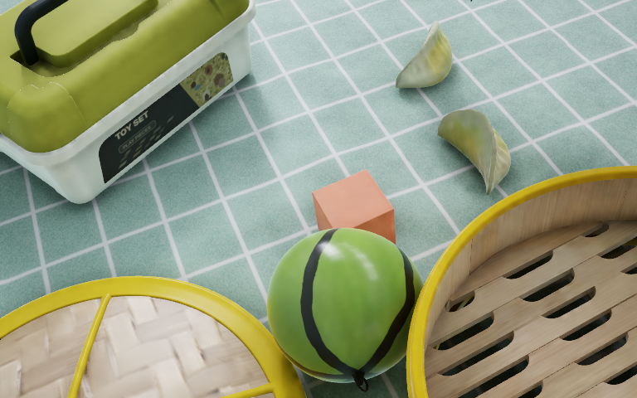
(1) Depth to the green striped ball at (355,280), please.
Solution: approx. 31.7 cm
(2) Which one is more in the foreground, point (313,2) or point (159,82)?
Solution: point (159,82)
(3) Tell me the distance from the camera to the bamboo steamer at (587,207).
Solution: approx. 37.1 cm
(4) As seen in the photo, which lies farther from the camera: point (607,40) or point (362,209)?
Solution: point (607,40)
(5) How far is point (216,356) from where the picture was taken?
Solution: approx. 35.6 cm
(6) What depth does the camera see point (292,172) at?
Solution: approx. 46.2 cm
